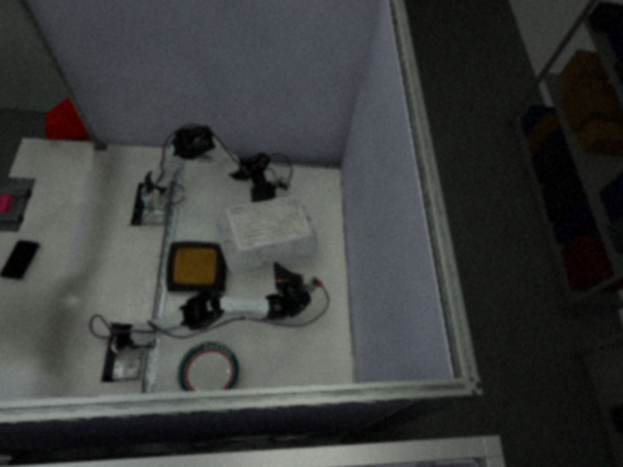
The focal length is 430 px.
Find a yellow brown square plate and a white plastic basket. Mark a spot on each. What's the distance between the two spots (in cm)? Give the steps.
Yellow brown square plate: at (194, 269), depth ≈ 167.8 cm
White plastic basket: at (240, 263), depth ≈ 154.8 cm
Gap across the image ≈ 21.9 cm
Depth gap = 167.8 − 154.8 = 13.0 cm
Total distance = √(gap across the image² + depth gap²) = √(21.9² + 13.0²) = 25.5 cm
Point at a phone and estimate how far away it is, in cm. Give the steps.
Position in the image: (24, 255)
Edges: (10, 279), (29, 241)
Size in the image = √((29 − 10)² + (279 − 241)²) = 42 px
True size ≈ 15.6 cm
Distance from the camera = focal length × true size / size in the image = 430 × 15.6 / 42 = 159.7 cm
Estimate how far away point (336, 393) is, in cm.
71.1
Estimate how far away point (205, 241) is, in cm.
176.3
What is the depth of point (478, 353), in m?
2.587
